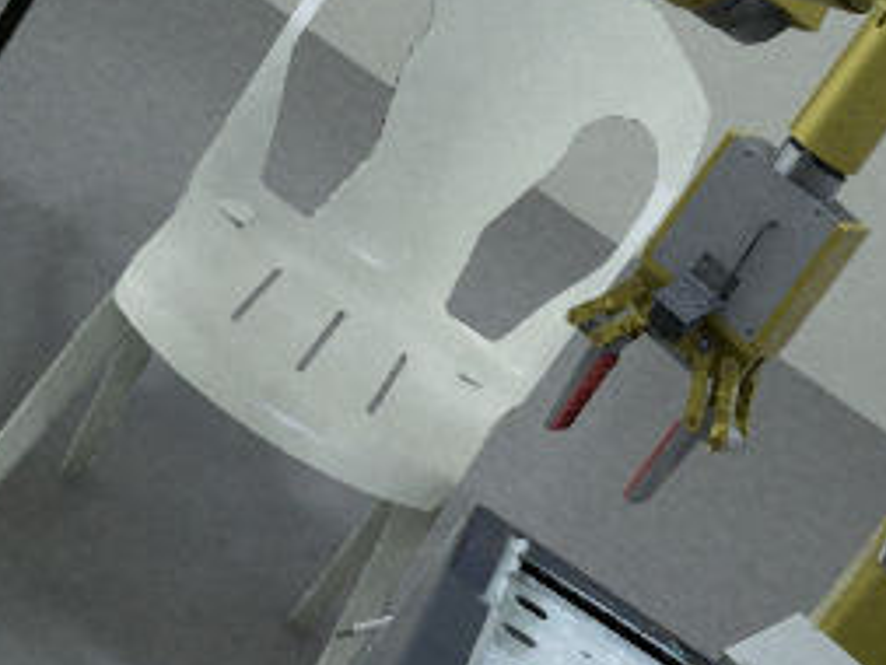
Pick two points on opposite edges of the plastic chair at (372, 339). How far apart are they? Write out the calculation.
Real size: about 39.0 cm
Endpoints: (175, 206), (500, 426)
Size in the image = sqrt((500 - 175)^2 + (426 - 206)^2) = 392 px
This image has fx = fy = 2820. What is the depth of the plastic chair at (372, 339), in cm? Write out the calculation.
Distance from the camera = focal length * real size / size in the image = 2820 * 39.0 / 392 = 280.6 cm
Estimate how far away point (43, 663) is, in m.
2.832
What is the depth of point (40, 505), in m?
3.094
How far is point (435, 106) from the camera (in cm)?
303.6
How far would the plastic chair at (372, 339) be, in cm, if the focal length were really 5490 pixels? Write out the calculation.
Distance from the camera = focal length * real size / size in the image = 5490 * 39.0 / 392 = 546.2 cm
